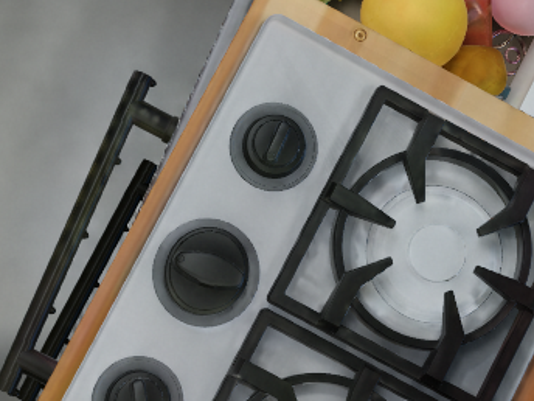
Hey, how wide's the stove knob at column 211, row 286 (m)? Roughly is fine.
0.05

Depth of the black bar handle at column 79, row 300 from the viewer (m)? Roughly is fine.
1.47

